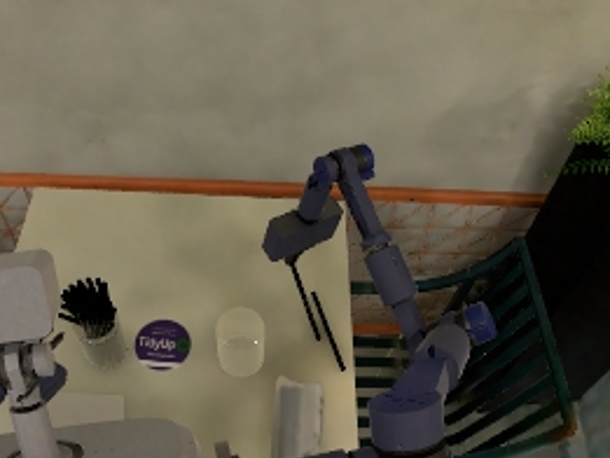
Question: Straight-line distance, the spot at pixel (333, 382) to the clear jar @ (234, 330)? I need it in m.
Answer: 0.24 m

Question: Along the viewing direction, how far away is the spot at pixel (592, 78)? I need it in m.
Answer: 1.30 m

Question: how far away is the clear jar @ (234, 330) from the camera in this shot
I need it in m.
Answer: 1.17 m

